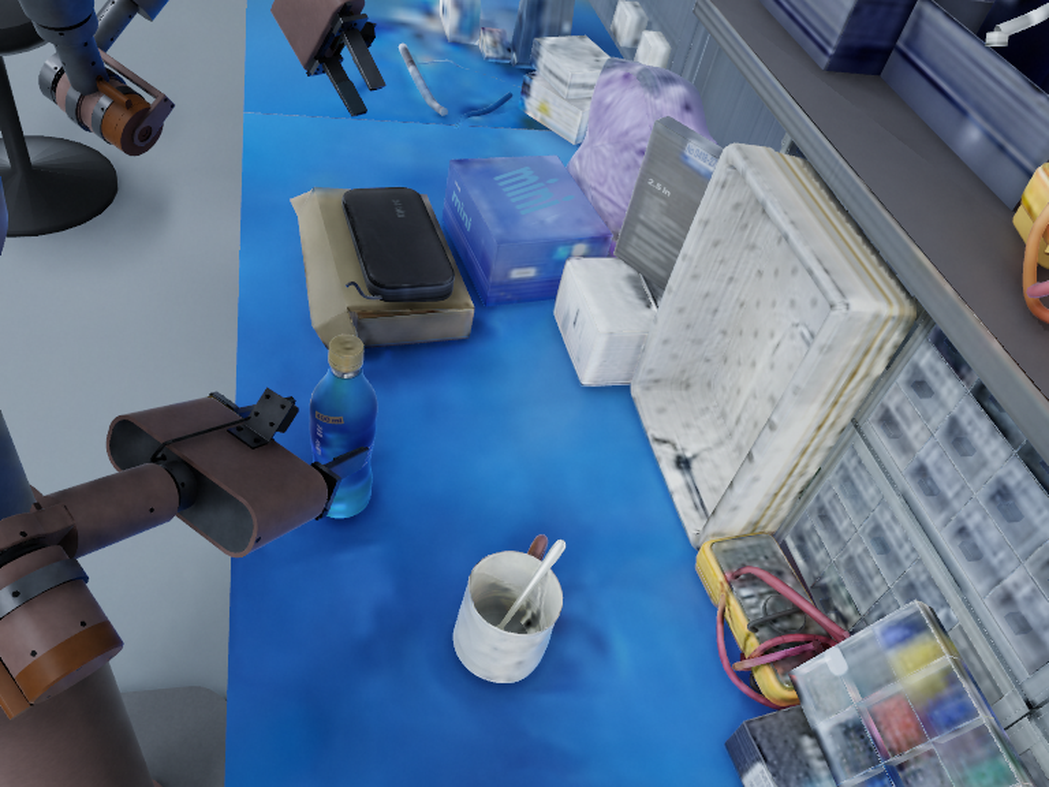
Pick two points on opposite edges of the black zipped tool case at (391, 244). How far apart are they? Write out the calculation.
True size: about 10.8 cm
Edges: (353, 247), (441, 242)
Size in pixels = sqrt((441 - 353)^2 + (247 - 242)^2) = 88 px
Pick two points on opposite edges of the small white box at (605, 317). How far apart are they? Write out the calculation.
True size: about 16.5 cm
Edges: (605, 258), (605, 384)
Size in pixels = 384 - 258 = 126 px
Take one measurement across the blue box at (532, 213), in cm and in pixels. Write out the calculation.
True size: about 19.0 cm
Edges: (457, 251), (581, 189)
Size in pixels = sqrt((581 - 457)^2 + (251 - 189)^2) = 139 px
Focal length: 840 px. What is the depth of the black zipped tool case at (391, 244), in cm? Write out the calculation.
Depth = focal length * true size / size in pixels = 840 * 10.8 / 88 = 103.1 cm
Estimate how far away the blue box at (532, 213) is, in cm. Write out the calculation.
Depth = focal length * true size / size in pixels = 840 * 19.0 / 139 = 114.8 cm
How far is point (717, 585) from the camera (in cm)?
82.9
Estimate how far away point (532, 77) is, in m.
1.460
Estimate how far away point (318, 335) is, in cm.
97.4
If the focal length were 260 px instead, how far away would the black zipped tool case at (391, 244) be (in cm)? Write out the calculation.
Depth = focal length * true size / size in pixels = 260 * 10.8 / 88 = 31.9 cm
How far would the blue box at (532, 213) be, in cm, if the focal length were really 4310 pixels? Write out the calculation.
Depth = focal length * true size / size in pixels = 4310 * 19.0 / 139 = 589.1 cm
